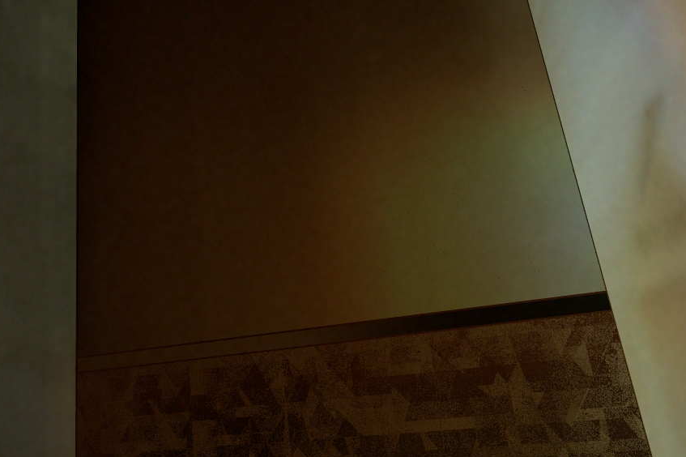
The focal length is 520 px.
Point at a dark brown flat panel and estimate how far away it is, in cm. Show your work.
Location: (225, 116)
Endpoints: (78, 178), (575, 176)
Size in pixels = sqrt((575 - 78)^2 + (178 - 176)^2) = 497 px
Physical size ≈ 52.6 cm
Distance = focal length * physical size / size in pixels = 520 * 52.6 / 497 = 55.0 cm
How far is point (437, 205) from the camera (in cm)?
49.0
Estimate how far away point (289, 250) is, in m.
0.522
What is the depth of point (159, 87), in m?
0.616
